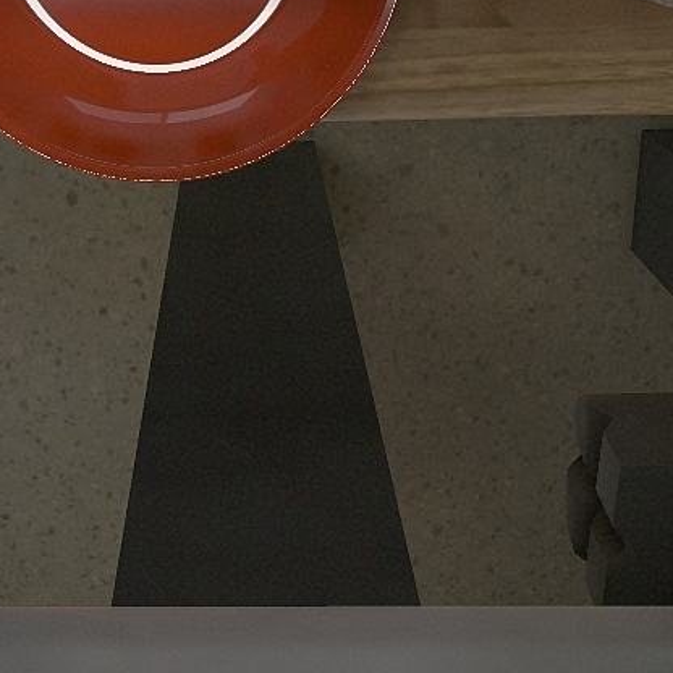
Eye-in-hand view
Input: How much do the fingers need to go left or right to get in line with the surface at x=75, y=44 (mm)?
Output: 62 millimeters left
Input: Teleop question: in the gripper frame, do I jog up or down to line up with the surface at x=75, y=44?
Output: down
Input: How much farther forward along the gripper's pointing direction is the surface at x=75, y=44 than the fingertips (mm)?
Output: 291 millimeters
